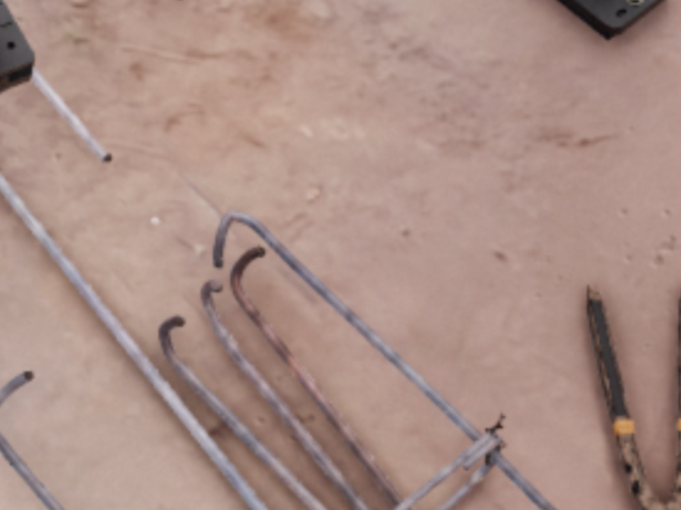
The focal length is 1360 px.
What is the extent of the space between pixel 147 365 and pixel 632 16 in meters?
0.478

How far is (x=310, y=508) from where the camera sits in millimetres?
922

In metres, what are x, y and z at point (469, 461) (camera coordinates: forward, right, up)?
(0.843, 0.081, -0.129)

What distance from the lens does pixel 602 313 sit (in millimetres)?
984

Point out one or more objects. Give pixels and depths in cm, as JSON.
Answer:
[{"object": "grey steel rebar cage", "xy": [481, 449], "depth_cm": 84.5}, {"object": "single long rebar", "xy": [229, 474], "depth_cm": 93.5}]

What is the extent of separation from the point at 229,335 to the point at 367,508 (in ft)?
0.543

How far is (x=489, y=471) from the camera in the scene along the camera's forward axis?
92.9 cm

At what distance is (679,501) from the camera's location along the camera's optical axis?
2.960 feet

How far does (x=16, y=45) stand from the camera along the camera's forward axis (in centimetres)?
97.0

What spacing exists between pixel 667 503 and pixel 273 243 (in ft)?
1.053

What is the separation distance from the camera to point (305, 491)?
3.039 feet

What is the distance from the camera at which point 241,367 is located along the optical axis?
38.31 inches

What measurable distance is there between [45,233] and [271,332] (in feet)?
0.664

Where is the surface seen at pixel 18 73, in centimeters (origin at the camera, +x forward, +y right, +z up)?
(98.3, -23.0, 13.0)

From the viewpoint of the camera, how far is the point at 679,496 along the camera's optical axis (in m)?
0.904
